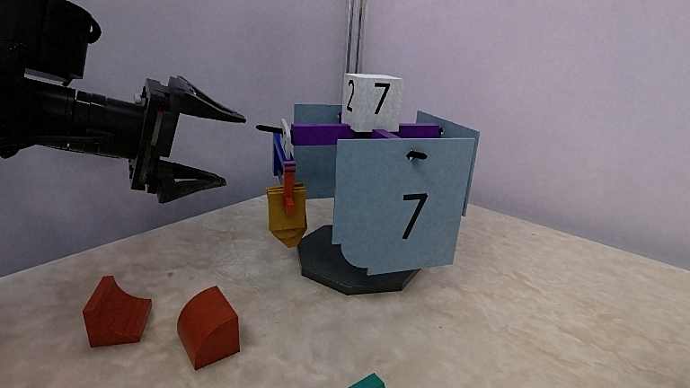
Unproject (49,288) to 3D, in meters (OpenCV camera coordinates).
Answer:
(-0.324, 0.104, 0.419)

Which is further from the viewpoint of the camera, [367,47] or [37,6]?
[367,47]

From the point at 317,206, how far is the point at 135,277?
0.311 m

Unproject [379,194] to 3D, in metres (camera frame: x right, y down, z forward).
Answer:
(0.033, 0.000, 0.364)

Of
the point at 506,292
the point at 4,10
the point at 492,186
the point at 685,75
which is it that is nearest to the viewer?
the point at 4,10

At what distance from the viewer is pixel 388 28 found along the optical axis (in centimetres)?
80.2

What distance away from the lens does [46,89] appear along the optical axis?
0.331 m

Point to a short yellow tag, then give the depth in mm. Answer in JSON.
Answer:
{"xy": [278, 216], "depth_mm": 438}

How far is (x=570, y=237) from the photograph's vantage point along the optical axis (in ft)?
2.033

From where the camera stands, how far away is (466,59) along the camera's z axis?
0.716m

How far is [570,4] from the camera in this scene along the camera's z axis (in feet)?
1.951

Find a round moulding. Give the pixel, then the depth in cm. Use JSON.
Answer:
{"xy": [213, 315], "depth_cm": 33.5}

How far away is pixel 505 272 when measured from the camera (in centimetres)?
50.4

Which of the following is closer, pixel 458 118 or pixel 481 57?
pixel 481 57

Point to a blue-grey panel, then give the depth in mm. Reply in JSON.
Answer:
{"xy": [379, 184], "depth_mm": 360}

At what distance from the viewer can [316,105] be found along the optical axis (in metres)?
0.527

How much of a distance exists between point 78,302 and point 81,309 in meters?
0.015

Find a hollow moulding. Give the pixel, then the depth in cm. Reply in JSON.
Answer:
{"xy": [122, 321], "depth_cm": 35.6}

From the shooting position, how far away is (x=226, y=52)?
635 millimetres

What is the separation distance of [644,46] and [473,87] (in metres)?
0.255

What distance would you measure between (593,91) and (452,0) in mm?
294
